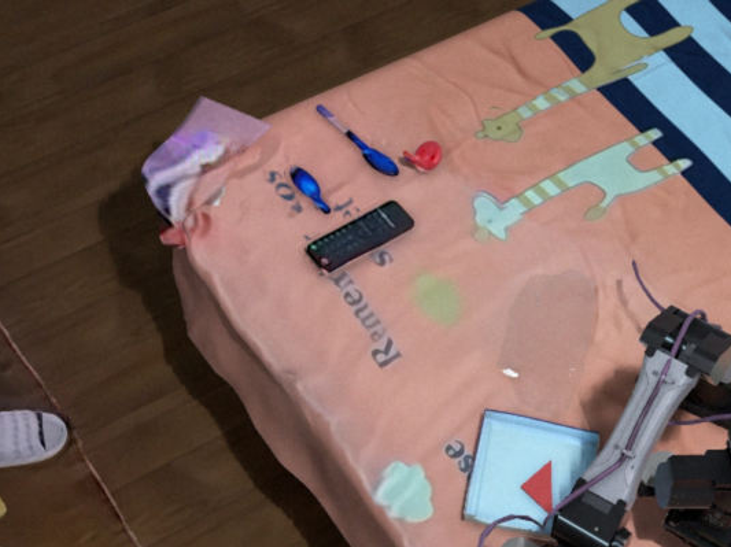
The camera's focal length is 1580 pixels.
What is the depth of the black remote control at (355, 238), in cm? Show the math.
Actual span ≈ 16.6 cm
Edge pixels: (314, 261), (405, 212)
Apparent span = √((405 − 314)² + (261 − 212)²) = 103 px
Distance = focal length × actual span ÷ apparent span = 1580 × 16.6 ÷ 103 = 254.6 cm
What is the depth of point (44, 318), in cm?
285.8
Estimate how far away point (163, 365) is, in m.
2.803
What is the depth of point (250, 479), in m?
2.666
